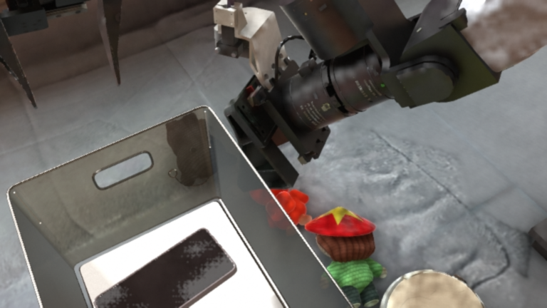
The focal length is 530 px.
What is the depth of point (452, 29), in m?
0.362
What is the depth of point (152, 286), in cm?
54.1
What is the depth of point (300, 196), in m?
0.586
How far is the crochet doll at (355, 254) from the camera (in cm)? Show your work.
Actual size ≈ 10.0 cm
Edges: (331, 210), (379, 298)
Size in pixels = √((379 − 331)² + (298 − 210)²) = 100 px
Distance from the camera = focal length × actual size / size in pixels = 530 × 10.0 / 100 = 53.0 cm
